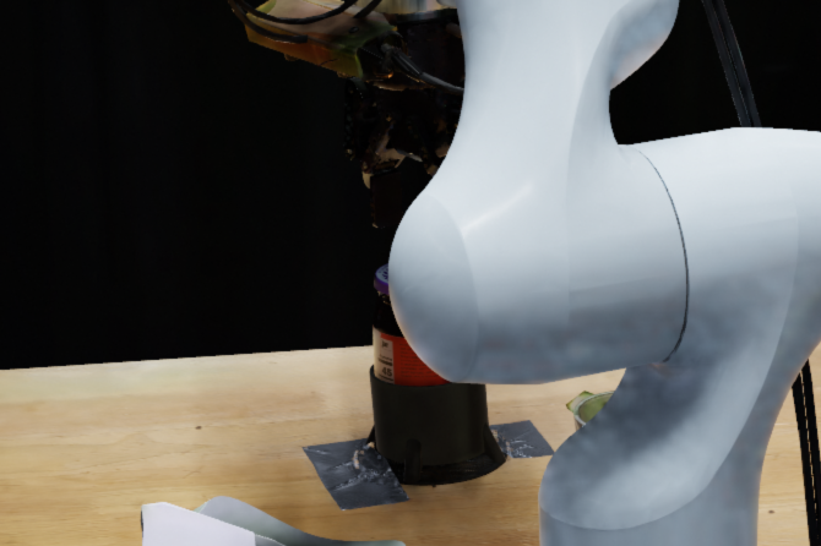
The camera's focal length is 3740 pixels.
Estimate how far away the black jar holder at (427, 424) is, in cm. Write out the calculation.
Real size ≈ 8.2 cm
Edge pixels: (373, 423), (492, 432)
Size in pixels = √((492 − 373)² + (432 − 423)²) = 119 px
Distance from the camera = focal length × real size / size in pixels = 3740 × 8.2 / 119 = 257.7 cm
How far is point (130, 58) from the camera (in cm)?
300.5
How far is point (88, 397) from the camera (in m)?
2.75
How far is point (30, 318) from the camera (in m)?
3.08
